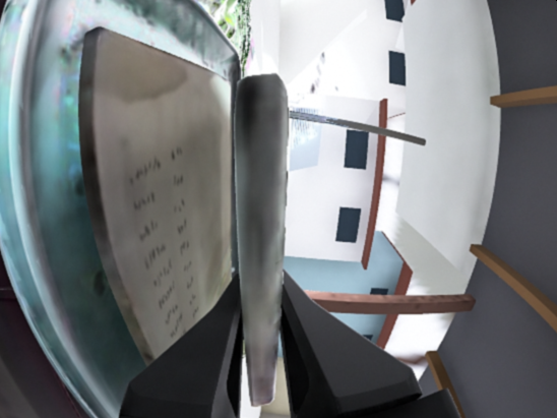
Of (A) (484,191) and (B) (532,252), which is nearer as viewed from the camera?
(B) (532,252)

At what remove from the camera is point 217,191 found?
6.98 inches

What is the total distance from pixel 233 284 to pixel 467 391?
172.1 cm

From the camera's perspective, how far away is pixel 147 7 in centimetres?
8.3

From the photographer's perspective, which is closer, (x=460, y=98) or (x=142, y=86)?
(x=142, y=86)

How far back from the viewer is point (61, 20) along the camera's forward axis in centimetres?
4.3

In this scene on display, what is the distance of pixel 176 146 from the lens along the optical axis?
121 mm

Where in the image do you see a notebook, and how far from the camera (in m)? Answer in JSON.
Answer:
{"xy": [127, 148], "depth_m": 0.083}

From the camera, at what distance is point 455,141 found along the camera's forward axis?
145.0cm

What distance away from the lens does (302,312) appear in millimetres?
67

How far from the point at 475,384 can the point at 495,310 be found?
17.70 inches

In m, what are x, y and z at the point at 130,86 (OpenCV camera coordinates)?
(-0.058, -0.049, 0.077)

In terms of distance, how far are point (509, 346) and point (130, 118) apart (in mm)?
1517

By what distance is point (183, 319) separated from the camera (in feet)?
0.443

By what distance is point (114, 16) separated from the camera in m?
0.067

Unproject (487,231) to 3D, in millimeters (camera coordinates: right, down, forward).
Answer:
(1228, 125, 1088)

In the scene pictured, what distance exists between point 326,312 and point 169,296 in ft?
0.300

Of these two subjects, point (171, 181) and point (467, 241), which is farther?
point (467, 241)
